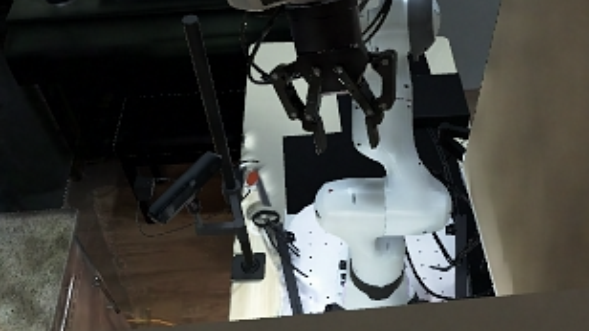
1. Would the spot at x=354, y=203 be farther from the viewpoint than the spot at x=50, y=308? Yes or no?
No.
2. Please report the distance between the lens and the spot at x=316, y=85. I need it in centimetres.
64.1 cm.
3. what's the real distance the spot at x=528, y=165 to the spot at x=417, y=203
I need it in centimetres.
48.7 cm.
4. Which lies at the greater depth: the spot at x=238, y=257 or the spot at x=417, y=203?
The spot at x=238, y=257.
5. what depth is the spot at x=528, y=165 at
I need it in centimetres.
54.6 cm.
